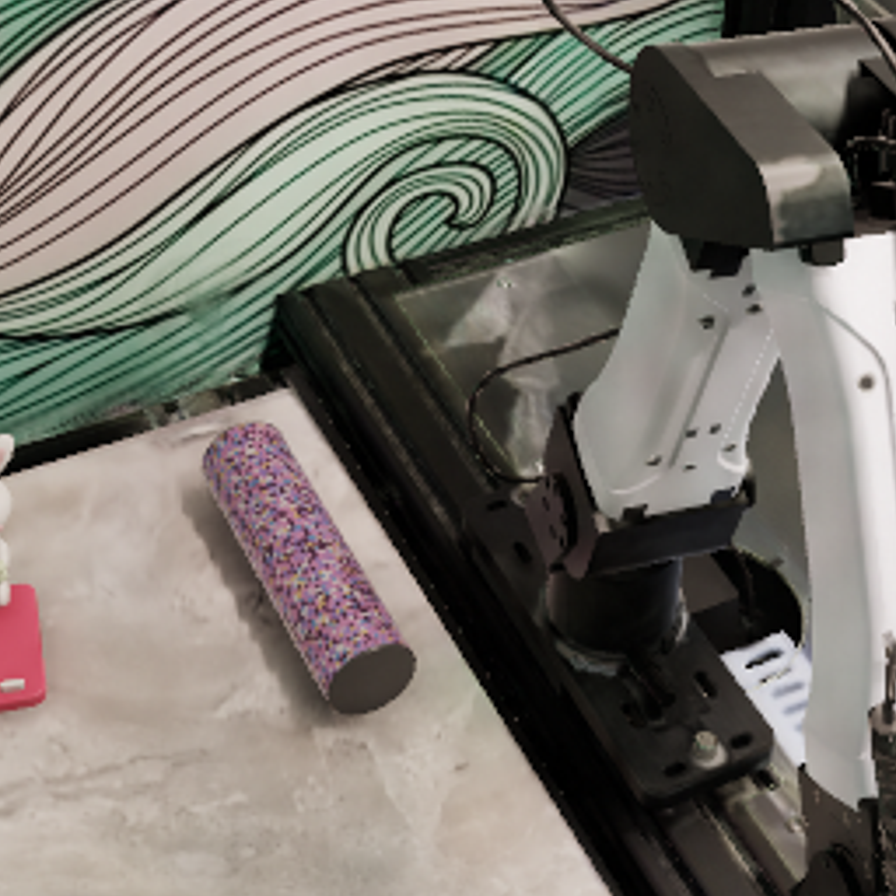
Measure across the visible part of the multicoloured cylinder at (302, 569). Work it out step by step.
Real span ≈ 4.3 cm
Edges: (266, 591), (345, 543)
Span in pixels = √((345 - 266)² + (591 - 543)²) = 92 px
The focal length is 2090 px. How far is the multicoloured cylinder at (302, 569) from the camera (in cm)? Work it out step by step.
Distance from the camera = focal length × real span / span in pixels = 2090 × 4.3 / 92 = 97.7 cm
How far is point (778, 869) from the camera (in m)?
0.93
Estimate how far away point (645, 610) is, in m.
0.95
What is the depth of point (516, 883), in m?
0.91
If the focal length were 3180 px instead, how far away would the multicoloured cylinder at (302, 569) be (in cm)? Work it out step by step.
Distance from the camera = focal length × real span / span in pixels = 3180 × 4.3 / 92 = 148.6 cm
